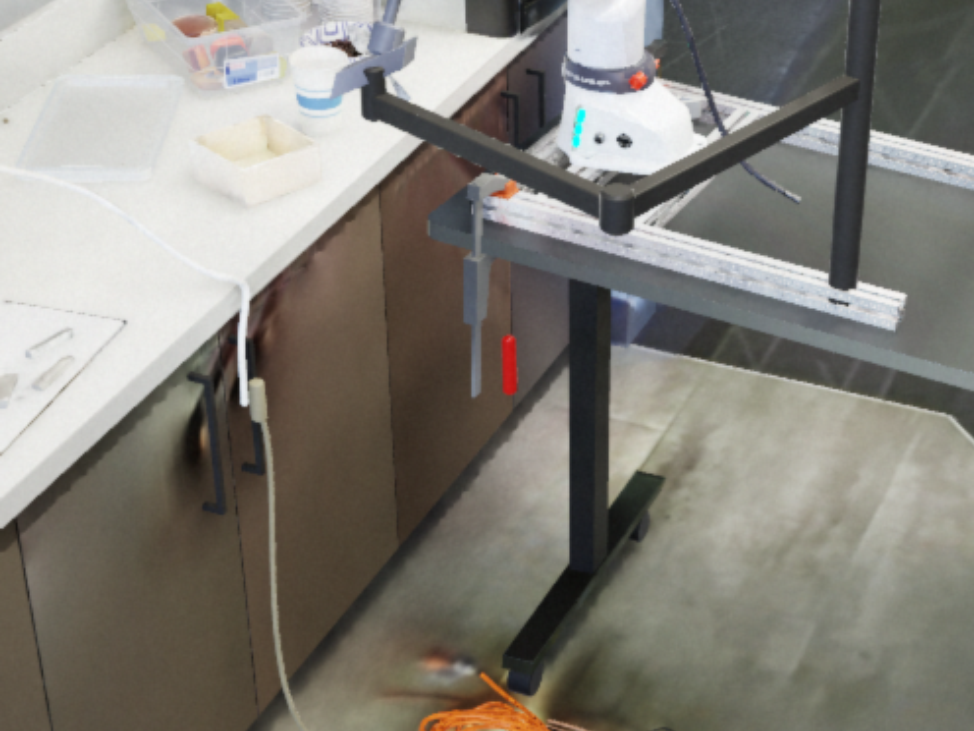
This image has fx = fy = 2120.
**For the beige box at 236,150, is its width over 0.098m? Write 1 for yes and 0 for no.**
1

**Camera distance of the clear plastic bin at 271,24 (meters)?**
3.26m.

**The clear plastic bin at 271,24 and the paper cup at 321,120: distance (meters)?**
0.20m.

**At what distance from the camera does the translucent bin lid at 105,146 appear (meters)?**
3.13m.

